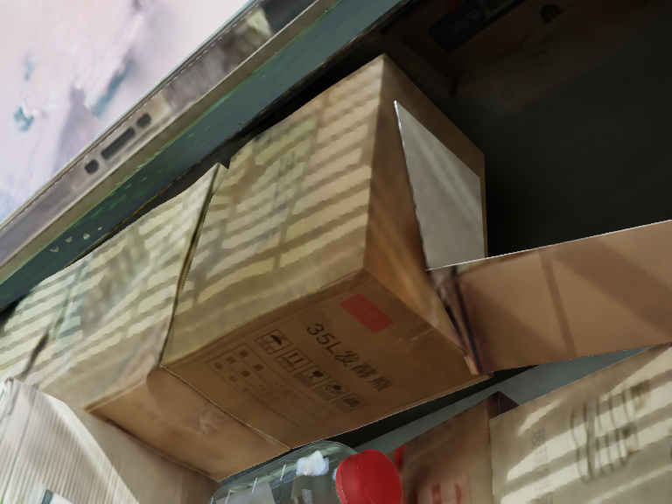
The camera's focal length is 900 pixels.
Query: How far into the scene is the brown cardboard at column 630, row 273, counting from the camera? Answer in feet. A rough figure will do.
Result: 4
Query: How far do you reckon the point at column 452, row 324 is from the point at column 671, row 430? Answer in feet. A rough figure will do.
Result: 1
Query: What is the distance between the point at column 340, row 322 and the point at column 528, row 264, measured point to point? Answer in feet. A rough figure will do.
Result: 1
Query: how far away is the point at column 429, row 306 from the brown cardboard at column 630, row 273
Answer in feet. A rough figure will do.
Result: 1
Query: Say the depth of the point at column 400, row 268. Answer in feet. A rough figure will do.
Result: 4
Query: Tell me how far into the scene the point at column 340, row 322 sits, measured from the camera. Answer in feet. A rough figure will do.
Result: 4
Query: Estimate how far from the lens the point at column 283, row 300 is. Answer in feet. A rough figure will do.
Result: 4
